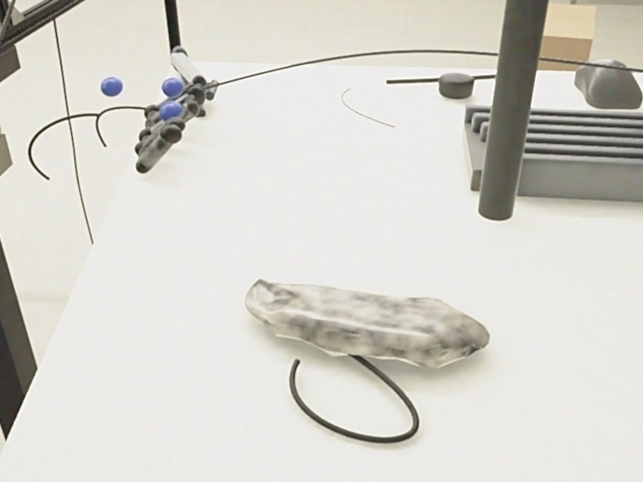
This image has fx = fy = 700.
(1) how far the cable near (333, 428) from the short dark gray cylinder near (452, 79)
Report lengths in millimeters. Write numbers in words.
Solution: four hundred eighty-six millimetres
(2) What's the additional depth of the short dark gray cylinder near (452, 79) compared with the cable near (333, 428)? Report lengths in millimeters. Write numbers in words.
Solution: three hundred eighty-five millimetres
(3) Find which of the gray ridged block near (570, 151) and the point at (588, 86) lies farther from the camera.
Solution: the point at (588, 86)
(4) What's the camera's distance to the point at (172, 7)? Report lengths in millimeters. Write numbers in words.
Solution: one thousand four hundred two millimetres
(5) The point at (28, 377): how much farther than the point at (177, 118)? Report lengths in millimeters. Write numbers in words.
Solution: four hundred four millimetres
